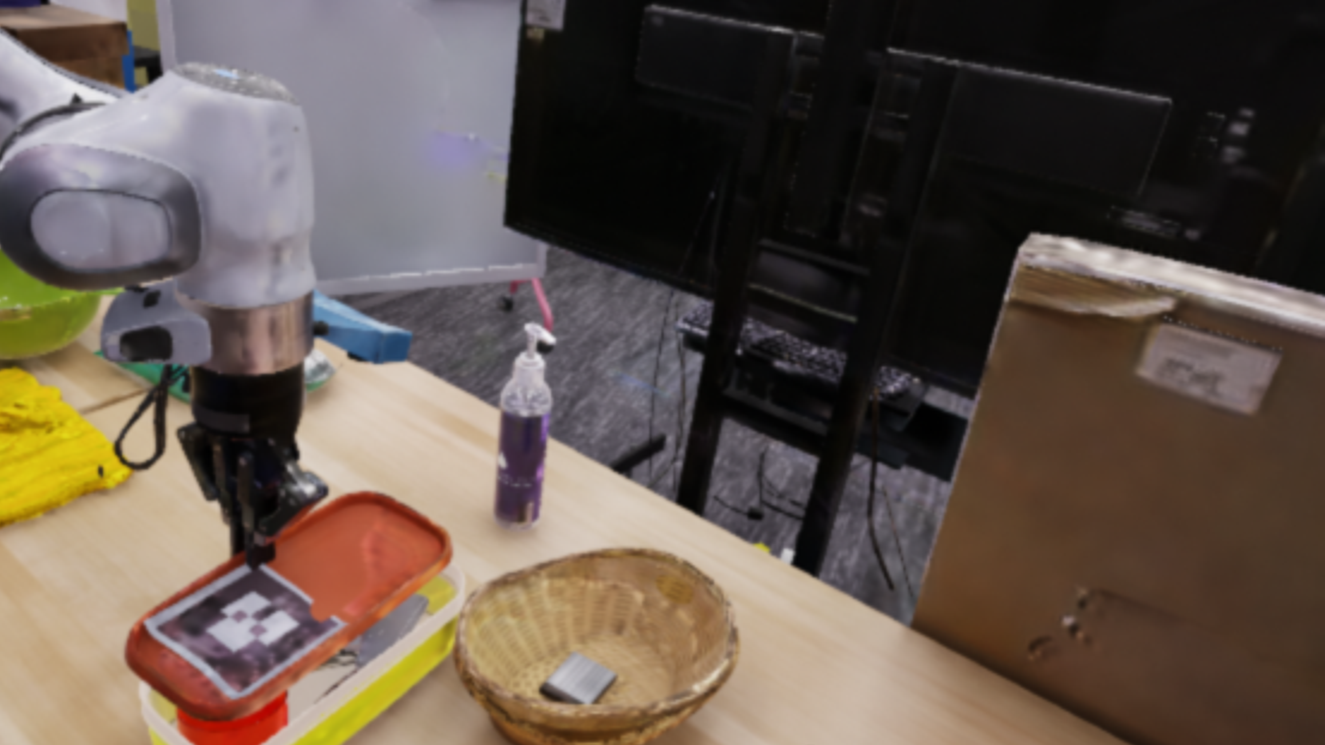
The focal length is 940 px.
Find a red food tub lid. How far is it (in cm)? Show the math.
Position in the image: (307, 597)
Edges: (157, 692), (422, 515)
Apparent size = sqrt((422 - 157)**2 + (692 - 515)**2) = 319 px
Real size ~ 24.2 cm
Distance = focal length * real size / apparent size = 940 * 24.2 / 319 = 71.3 cm
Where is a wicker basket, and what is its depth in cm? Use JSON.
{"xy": [537, 741], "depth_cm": 62.8}
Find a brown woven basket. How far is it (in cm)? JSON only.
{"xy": [669, 647], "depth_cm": 76.4}
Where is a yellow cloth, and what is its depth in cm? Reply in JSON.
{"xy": [15, 470], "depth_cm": 90.9}
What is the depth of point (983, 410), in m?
0.719
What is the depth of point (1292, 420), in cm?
58.5
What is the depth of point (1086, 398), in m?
0.663
